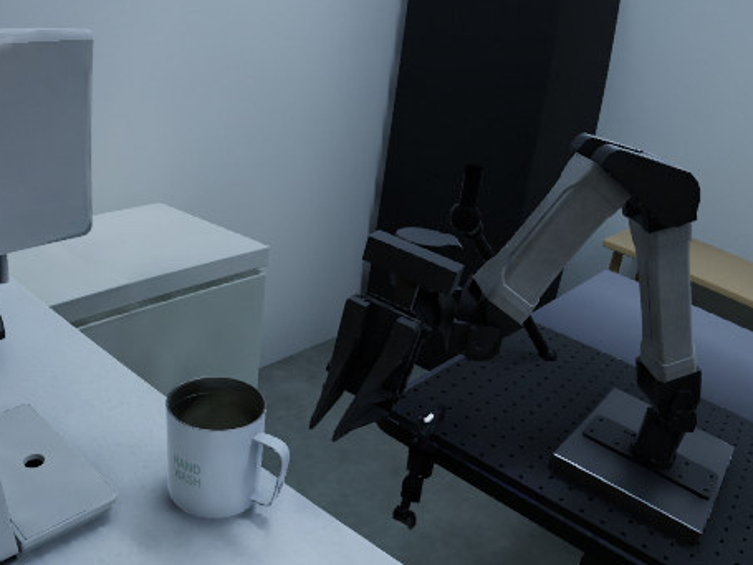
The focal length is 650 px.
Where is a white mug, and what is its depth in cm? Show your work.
Pixel: (227, 471)
Endpoints: (226, 377), (229, 516)
Apparent size = √((229 − 226)² + (516 − 377)²) = 139 px
Actual size ≈ 12.1 cm
Distance from the camera = focal length × actual size / apparent size = 650 × 12.1 / 139 = 56.6 cm
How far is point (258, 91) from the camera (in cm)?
189.7
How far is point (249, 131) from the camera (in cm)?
194.1
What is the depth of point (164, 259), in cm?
140.6
